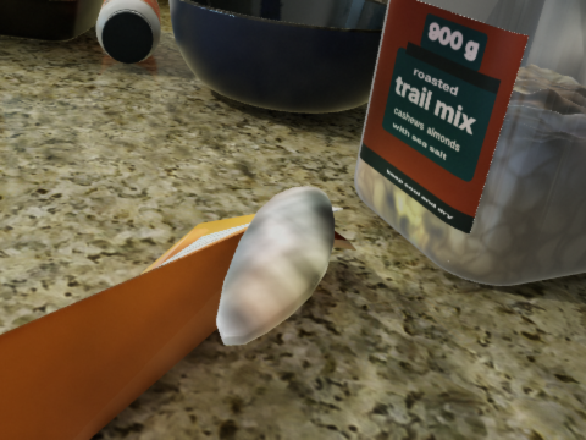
[request] Distance of pixel 404,116 relative to the orange food package at 116,328? Reply in plain English.
[reply] I'd say 18.2 centimetres.
[request] How far away from the viewer does the orange food package at 116,328 sit? Reply in plain English.
[reply] 16.7 centimetres from the camera.
[request] Quick check: how far is pixel 203,37 from pixel 393,402? Reply in plain English.
[reply] Around 28.7 centimetres, point to point.
